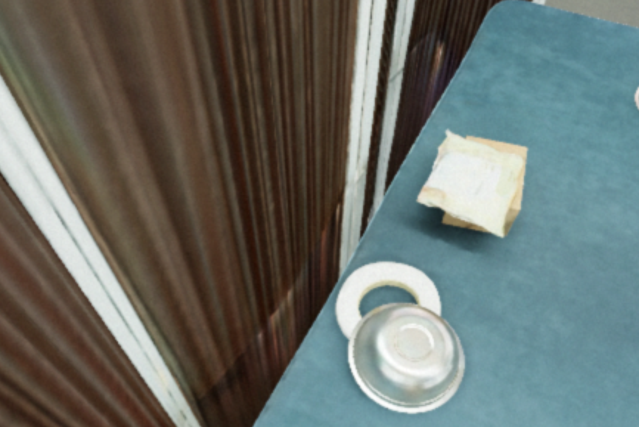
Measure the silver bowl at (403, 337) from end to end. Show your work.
Actual size ≈ 13.1 cm
Opposite edges: (364, 316), (448, 400)
Size in the image = √((448 − 364)² + (400 − 316)²) = 119 px
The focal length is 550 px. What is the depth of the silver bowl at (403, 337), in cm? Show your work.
Depth = focal length × actual size ÷ size in the image = 550 × 13.1 ÷ 119 = 60.5 cm
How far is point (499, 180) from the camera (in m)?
0.680
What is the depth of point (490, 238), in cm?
72.5
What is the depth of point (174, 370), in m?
0.685
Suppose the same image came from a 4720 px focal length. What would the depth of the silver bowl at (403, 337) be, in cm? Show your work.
Depth = focal length × actual size ÷ size in the image = 4720 × 13.1 ÷ 119 = 519.6 cm
